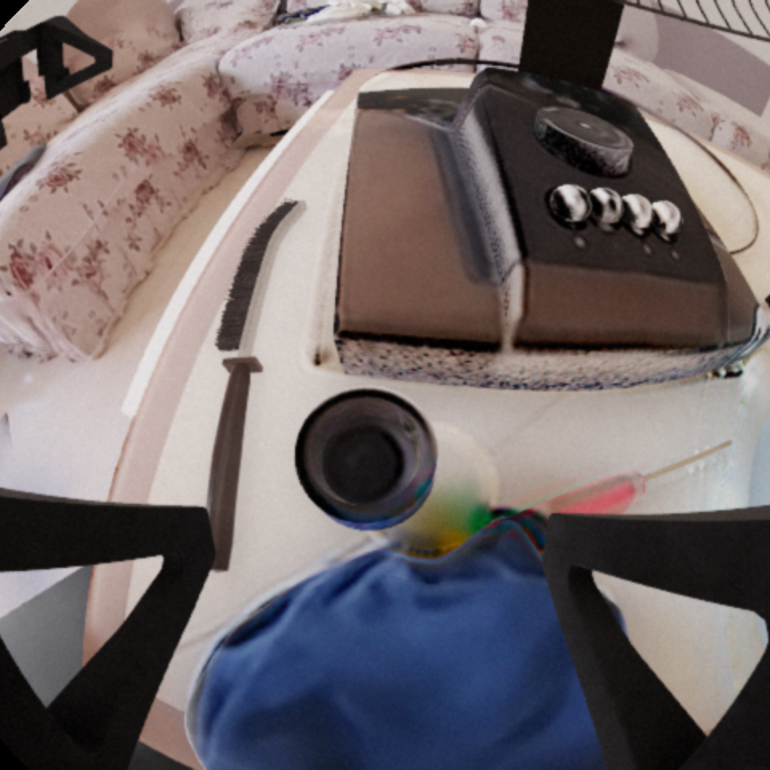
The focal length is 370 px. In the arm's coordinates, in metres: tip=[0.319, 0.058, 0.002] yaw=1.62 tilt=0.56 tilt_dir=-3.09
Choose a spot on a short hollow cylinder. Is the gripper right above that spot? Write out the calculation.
Short hollow cylinder: at (366, 462)
Going straight down, the gripper lands at: (386, 552)
Error right in the picture ≈ -0.008 m
Error up in the picture ≈ 0.035 m
Picture right, in the arm's axes = (cos(yaw), sin(yaw)) = (cos(1.62), sin(1.62)) = (-0.049, 0.999)
Picture up, in the arm's axes = (-sin(yaw), cos(yaw)) = (-0.999, -0.049)
Move = error right × picture right + error up × picture up = -0.008 × (-0.049, 0.999) + 0.035 × (-0.999, -0.049) = (-0.035, -0.010) m
Target = tip + move = (0.319, 0.058) + (-0.035, -0.010) = (0.284, 0.048) m
Distance to move = √((-0.035)² + (-0.010)²) = 0.036 m
Lined up (within 0.02 m)? 0.036 ≥ 0.02, so no
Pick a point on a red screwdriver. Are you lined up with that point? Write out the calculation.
Red screwdriver: at (600, 491)
Going straight down, the gripper lands at: (386, 552)
Error right in the picture ≈ 0.083 m
Error up in the picture ≈ 0.018 m
Picture right, in the arm's axes = (cos(yaw), sin(yaw)) = (cos(1.62), sin(1.62)) = (-0.049, 0.999)
Picture up, in the arm's axes = (-sin(yaw), cos(yaw)) = (-0.999, -0.049)
Move = error right × picture right + error up × picture up = 0.083 × (-0.049, 0.999) + 0.018 × (-0.999, -0.049) = (-0.022, 0.082) m
Target = tip + move = (0.319, 0.058) + (-0.022, 0.082) = (0.297, 0.140) m
Distance to move = √((-0.022)² + 0.082²) = 0.085 m
Lined up (within 0.02 m)? 0.085 ≥ 0.02, so no
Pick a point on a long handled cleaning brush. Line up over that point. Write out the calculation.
Long handled cleaning brush: at (260, 251)
Going straight down, the gripper lands at: (386, 552)
Error right in the picture ≈ -0.079 m
Error up in the picture ≈ 0.159 m
Picture right, in the arm's axes = (cos(yaw), sin(yaw)) = (cos(1.62), sin(1.62)) = (-0.049, 0.999)
Picture up, in the arm's axes = (-sin(yaw), cos(yaw)) = (-0.999, -0.049)
Move = error right × picture right + error up × picture up = -0.079 × (-0.049, 0.999) + 0.159 × (-0.999, -0.049) = (-0.155, -0.087) m
Target = tip + move = (0.319, 0.058) + (-0.155, -0.087) = (0.164, -0.029) m
Distance to move = √((-0.155)² + (-0.087)²) = 0.178 m
Lined up before the move (within 0.02 m)? 0.178 ≥ 0.02, so no
